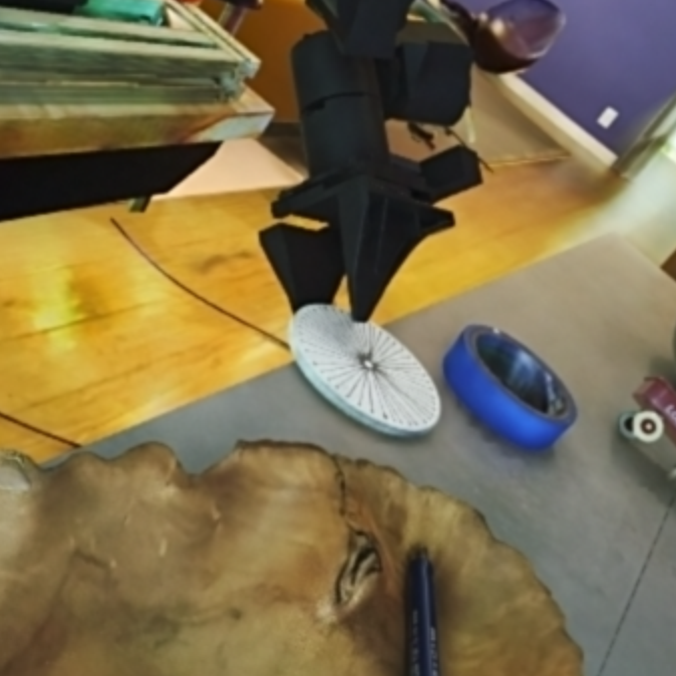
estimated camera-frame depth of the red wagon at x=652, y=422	649 mm
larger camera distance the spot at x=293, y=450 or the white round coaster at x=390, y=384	the white round coaster at x=390, y=384
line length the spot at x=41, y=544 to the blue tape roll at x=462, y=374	349 mm
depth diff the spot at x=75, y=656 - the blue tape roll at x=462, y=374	-302 mm
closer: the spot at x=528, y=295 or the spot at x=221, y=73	the spot at x=221, y=73
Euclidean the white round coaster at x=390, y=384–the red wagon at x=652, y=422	232 mm
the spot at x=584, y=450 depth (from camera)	634 mm
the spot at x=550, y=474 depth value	577 mm
